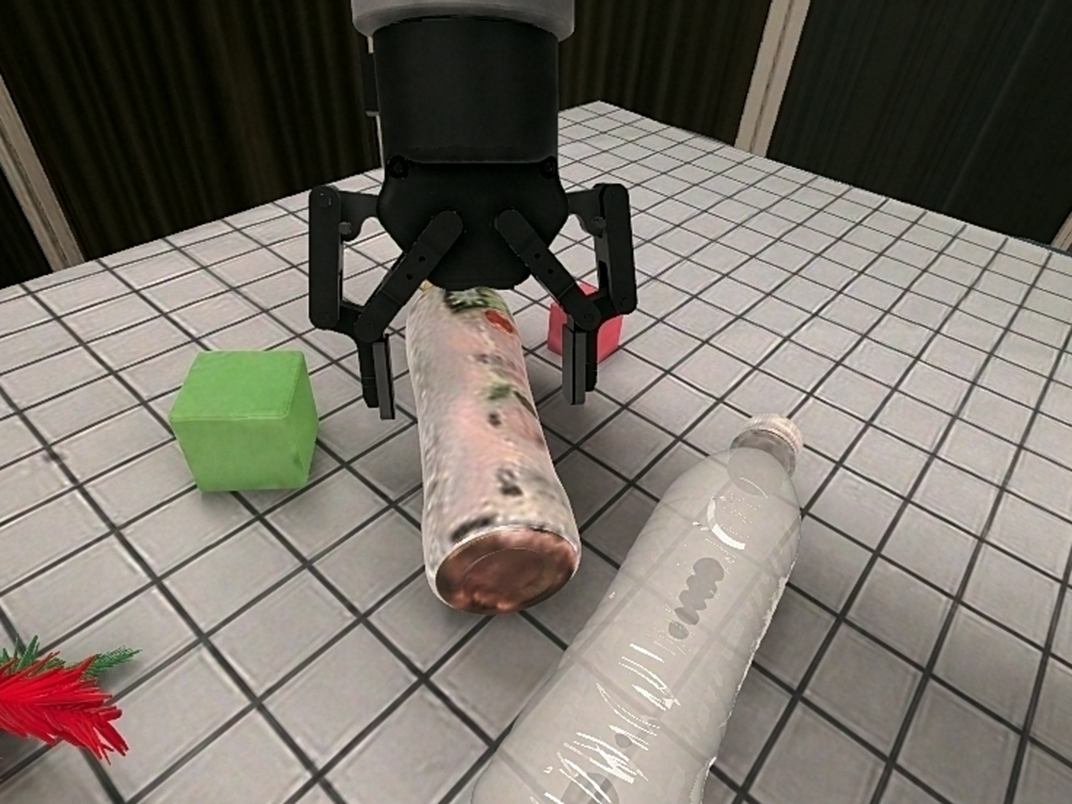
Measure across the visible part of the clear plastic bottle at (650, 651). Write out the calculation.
Physical size ~ 5.4 cm
Opposite edges: (592, 614), (733, 705)
Size in the image = sqrt((733 - 592)**2 + (705 - 614)**2) = 168 px
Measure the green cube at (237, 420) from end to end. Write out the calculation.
Physical size ~ 7.3 cm
Opposite edges: (169, 422), (318, 419)
Size in the image = sqrt((318 - 169)**2 + (422 - 419)**2) = 149 px
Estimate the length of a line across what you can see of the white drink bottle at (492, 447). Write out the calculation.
Physical size ~ 5.6 cm
Opposite edges: (421, 453), (546, 443)
Size in the image = sqrt((546 - 421)**2 + (453 - 443)**2) = 125 px
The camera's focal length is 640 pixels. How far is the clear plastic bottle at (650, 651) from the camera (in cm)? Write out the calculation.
Distance from the camera = focal length * physical size / size in the image = 640 * 5.4 / 168 = 20.6 cm
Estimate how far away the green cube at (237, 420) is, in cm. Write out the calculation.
Distance from the camera = focal length * physical size / size in the image = 640 * 7.3 / 149 = 31.4 cm
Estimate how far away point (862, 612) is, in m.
0.290
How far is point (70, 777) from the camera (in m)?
0.217
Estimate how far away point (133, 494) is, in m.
0.306
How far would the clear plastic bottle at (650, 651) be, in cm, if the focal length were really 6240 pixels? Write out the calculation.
Distance from the camera = focal length * physical size / size in the image = 6240 * 5.4 / 168 = 200.6 cm
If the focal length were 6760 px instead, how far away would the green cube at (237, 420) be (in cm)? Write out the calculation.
Distance from the camera = focal length * physical size / size in the image = 6760 * 7.3 / 149 = 331.2 cm
